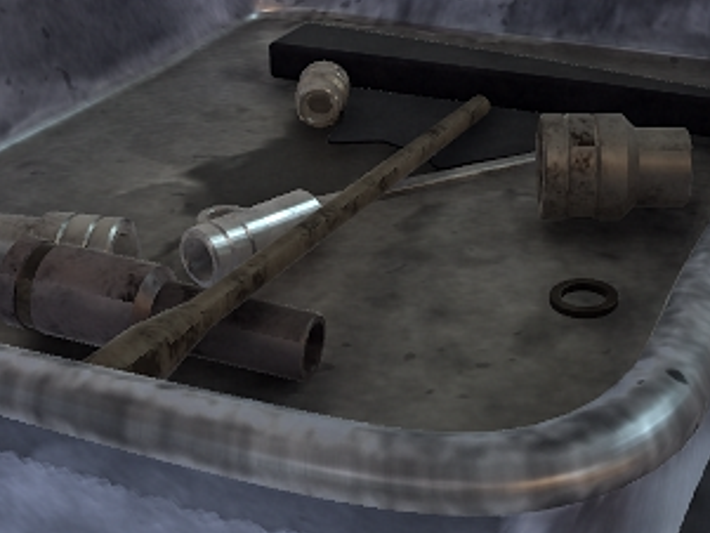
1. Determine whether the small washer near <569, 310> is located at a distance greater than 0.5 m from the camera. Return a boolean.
False
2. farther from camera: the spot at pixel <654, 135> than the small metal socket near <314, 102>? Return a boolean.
False
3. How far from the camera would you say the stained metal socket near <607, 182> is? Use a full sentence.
Measured from the camera, the stained metal socket near <607, 182> is 0.36 m away.
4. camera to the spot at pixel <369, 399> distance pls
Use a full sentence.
The z-distance from the camera to the spot at pixel <369, 399> is 0.29 m.
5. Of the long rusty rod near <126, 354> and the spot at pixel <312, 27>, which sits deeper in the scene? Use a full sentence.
Between the spot at pixel <312, 27> and the long rusty rod near <126, 354>, the one that lies farther from the camera is the spot at pixel <312, 27>.
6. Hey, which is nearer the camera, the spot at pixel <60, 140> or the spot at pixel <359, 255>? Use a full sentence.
Between the spot at pixel <359, 255> and the spot at pixel <60, 140>, the nearer to the camera turns out to be the spot at pixel <359, 255>.
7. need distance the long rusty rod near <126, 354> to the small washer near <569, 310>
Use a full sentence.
The Euclidean distance from the long rusty rod near <126, 354> to the small washer near <569, 310> measures 0.12 m.
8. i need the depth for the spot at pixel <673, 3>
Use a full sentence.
In this image, the depth of the spot at pixel <673, 3> is roughly 0.49 m.
